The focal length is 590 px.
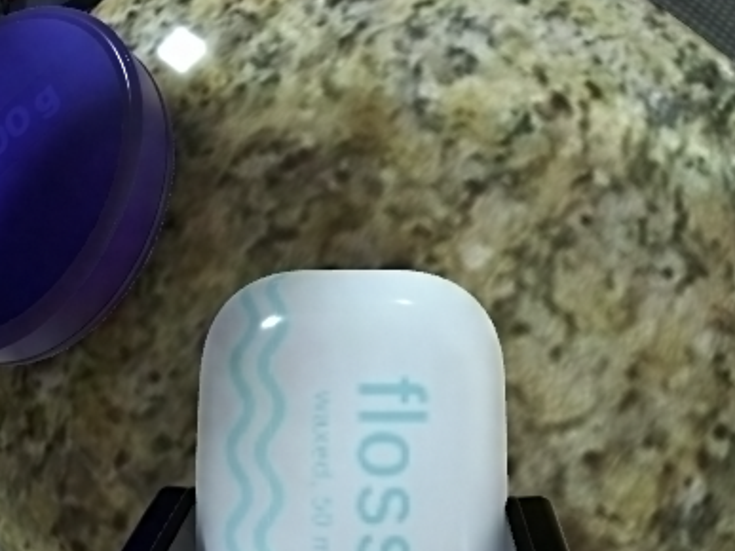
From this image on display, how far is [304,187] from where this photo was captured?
16.3cm

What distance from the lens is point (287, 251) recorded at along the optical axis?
0.160 meters

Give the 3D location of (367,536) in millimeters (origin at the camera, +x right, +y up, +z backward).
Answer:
(0, -33, -69)

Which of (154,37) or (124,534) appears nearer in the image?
(124,534)

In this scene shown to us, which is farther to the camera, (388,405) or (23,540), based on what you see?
(23,540)

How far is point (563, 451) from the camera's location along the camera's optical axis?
14.4 cm

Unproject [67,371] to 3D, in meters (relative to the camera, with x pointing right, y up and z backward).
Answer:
(-0.089, -0.028, -0.158)

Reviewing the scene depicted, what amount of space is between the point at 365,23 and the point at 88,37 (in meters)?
0.086

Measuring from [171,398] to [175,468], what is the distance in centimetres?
1.9

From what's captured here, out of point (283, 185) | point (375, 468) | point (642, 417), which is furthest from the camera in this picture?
point (283, 185)

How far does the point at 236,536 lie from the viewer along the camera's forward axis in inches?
2.77

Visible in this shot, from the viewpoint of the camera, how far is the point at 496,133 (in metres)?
0.163

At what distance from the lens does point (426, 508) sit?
0.070 meters

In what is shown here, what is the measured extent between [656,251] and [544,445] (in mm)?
63

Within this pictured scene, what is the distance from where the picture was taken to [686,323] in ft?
0.484

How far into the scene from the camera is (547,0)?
0.171 metres

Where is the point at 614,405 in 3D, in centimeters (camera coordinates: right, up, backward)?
(6.5, -3.5, -14.5)

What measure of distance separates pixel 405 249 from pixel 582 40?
8.8 cm

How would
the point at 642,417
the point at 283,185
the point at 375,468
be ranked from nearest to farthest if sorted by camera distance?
the point at 375,468 → the point at 642,417 → the point at 283,185

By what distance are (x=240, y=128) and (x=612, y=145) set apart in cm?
11.0

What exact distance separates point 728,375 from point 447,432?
0.380 feet

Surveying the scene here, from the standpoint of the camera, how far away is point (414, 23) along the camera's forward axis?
172 mm

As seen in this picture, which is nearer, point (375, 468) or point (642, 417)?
point (375, 468)
